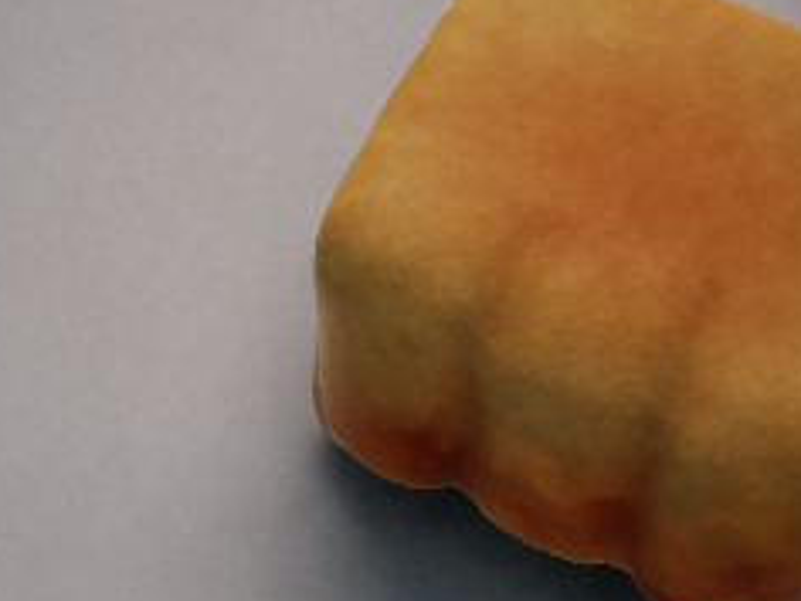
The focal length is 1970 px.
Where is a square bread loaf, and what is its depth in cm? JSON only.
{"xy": [670, 341], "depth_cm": 25.5}
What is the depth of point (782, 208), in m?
0.27
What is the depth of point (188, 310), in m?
0.31
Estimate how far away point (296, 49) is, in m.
0.35
